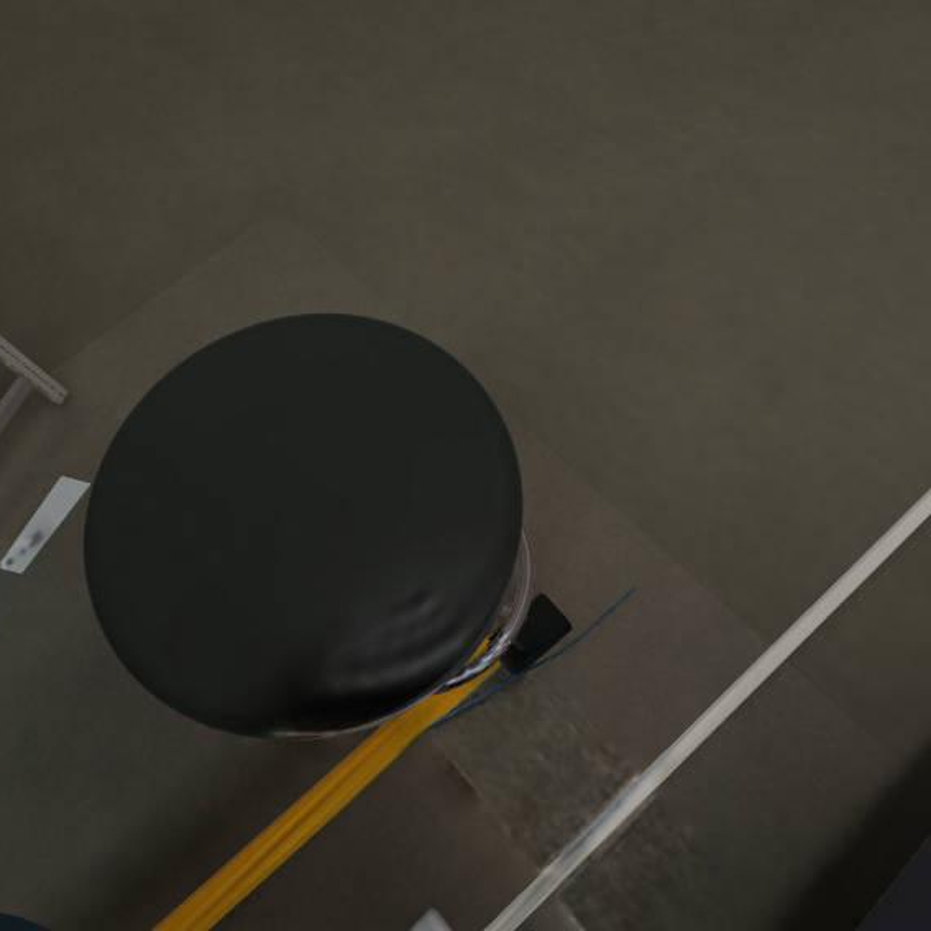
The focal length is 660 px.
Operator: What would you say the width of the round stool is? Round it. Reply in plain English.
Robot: Side to side, the width of the round stool is about 30 cm.
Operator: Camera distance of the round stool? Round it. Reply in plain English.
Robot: The round stool appears at a camera distance of 45 cm.
